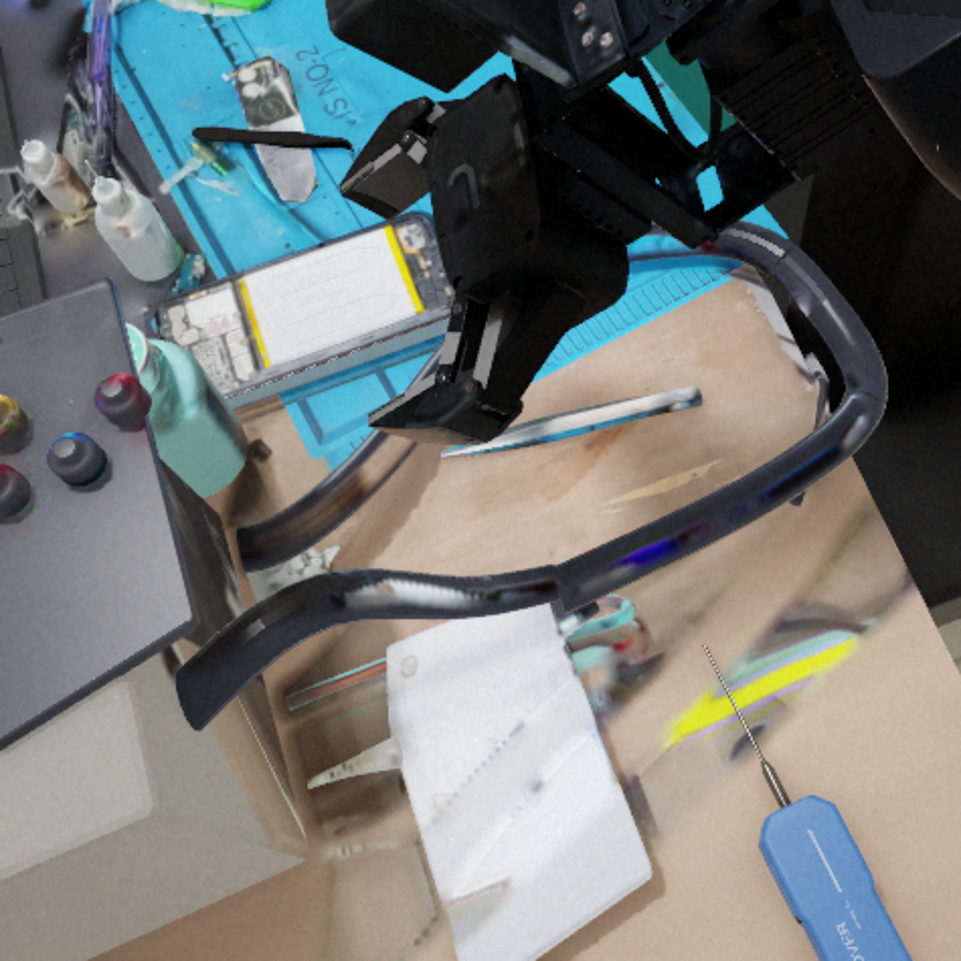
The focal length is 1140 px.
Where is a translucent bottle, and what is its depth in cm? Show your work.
Position in the image: (160, 257)
Opposite edges: (111, 247), (159, 215)
Size in the image = √((159 − 111)² + (247 − 215)²) = 58 px
True size ≈ 3.2 cm
Depth = focal length × true size ÷ size in the image = 1140 × 3.2 ÷ 58 = 62.9 cm
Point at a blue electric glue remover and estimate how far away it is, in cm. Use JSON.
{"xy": [812, 844], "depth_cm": 52.2}
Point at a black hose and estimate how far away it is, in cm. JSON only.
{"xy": [755, 245], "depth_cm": 66.0}
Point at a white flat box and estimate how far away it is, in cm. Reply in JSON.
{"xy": [516, 891], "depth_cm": 51.8}
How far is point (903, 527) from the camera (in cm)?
116.9
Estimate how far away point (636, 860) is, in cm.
52.2
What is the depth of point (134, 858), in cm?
41.5
